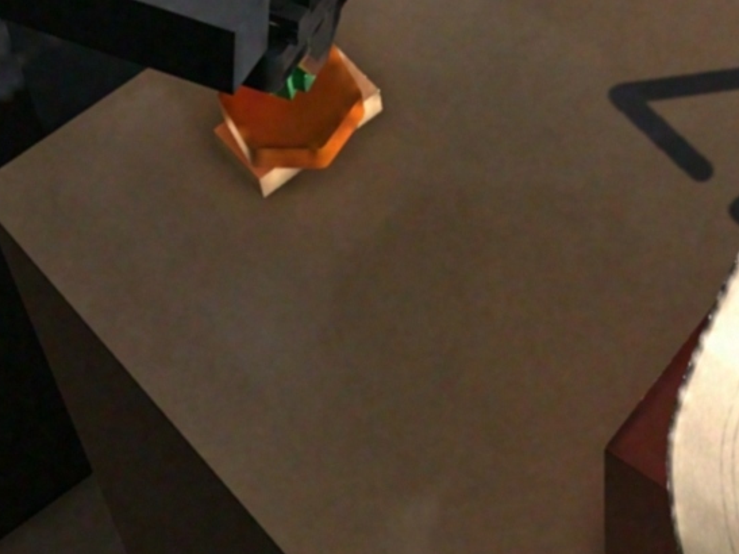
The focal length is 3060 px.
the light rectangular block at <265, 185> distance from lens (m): 1.139
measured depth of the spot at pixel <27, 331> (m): 1.618
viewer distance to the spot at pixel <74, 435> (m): 1.741
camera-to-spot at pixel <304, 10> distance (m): 0.979
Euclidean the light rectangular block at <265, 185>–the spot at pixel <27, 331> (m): 0.503
